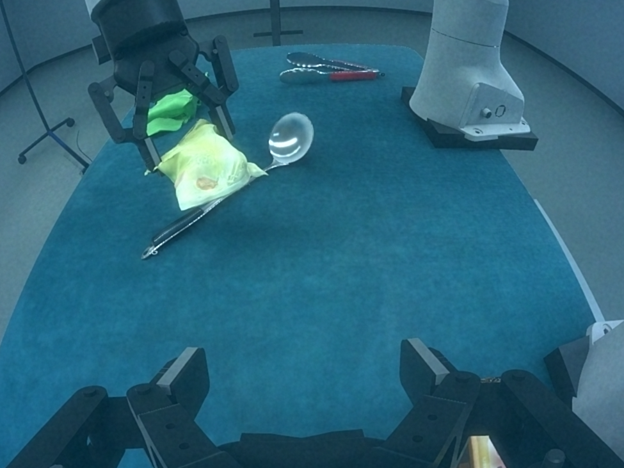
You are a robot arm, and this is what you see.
The camera sees the spot at (171, 414) at a depth of 0.068 meters.
Judging by eye, the silver ladle located at (290, 137) is 0.446 meters from the camera.
The distance from the camera to the pale yellow-green packet located at (195, 156) is 0.244 meters.
As the crow flies, the silver ladle located at (290, 137) to the pale yellow-green packet located at (195, 156) is 0.224 meters.
Looking through the camera, the spot at (594, 399) is about 0.167 meters away.
Straight-line distance, the spot at (106, 449) to the spot at (171, 414): 0.041 meters.
Of the spot at (449, 421) and the spot at (242, 399), the one farther from the camera is the spot at (242, 399).
The depth of the spot at (346, 101) is 0.560 meters.
